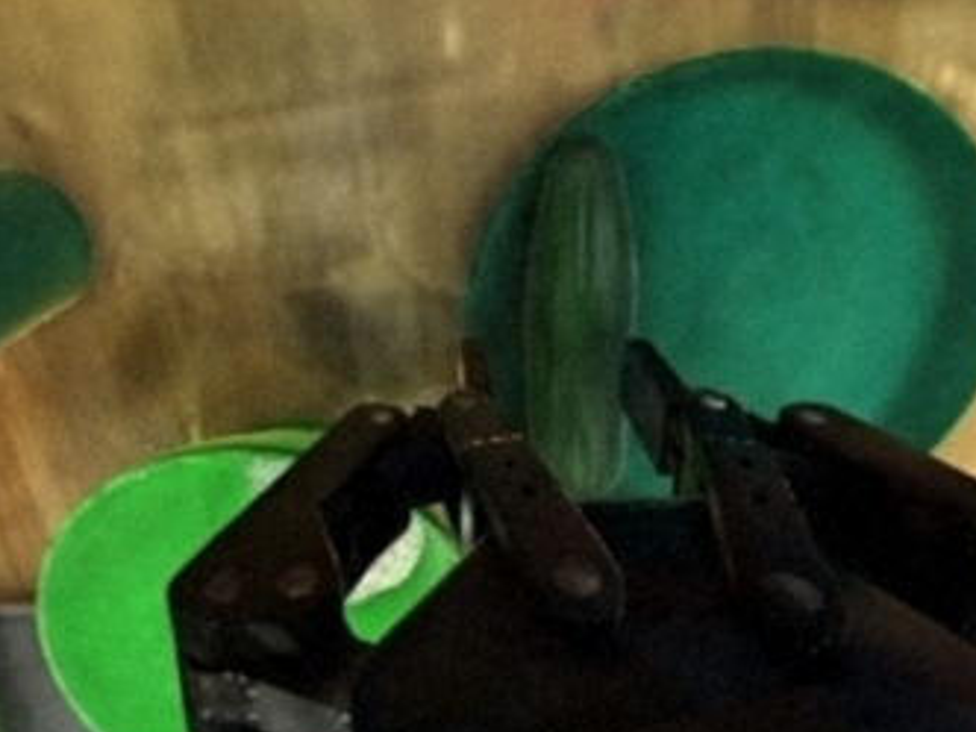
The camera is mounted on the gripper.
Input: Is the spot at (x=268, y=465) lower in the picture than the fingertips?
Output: Yes.
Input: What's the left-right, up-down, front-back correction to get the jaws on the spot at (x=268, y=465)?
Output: 109 mm to the left, 72 mm down and 51 mm forward to get there.
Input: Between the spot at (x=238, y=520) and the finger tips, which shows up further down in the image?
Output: In the image, the spot at (x=238, y=520) appears further down.
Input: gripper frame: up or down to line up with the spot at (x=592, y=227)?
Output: To aim directly at the spot at (x=592, y=227), the end effector must shift, in its own frame, up.
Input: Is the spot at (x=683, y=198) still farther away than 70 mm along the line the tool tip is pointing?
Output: no
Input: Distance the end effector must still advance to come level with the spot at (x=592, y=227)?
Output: Estimated 17 mm.
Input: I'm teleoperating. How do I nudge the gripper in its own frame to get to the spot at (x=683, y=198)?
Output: In the gripper frame, the offset from the fingertips to the spot at (x=683, y=198) is 52 mm to the right, 44 mm up and 48 mm forward.
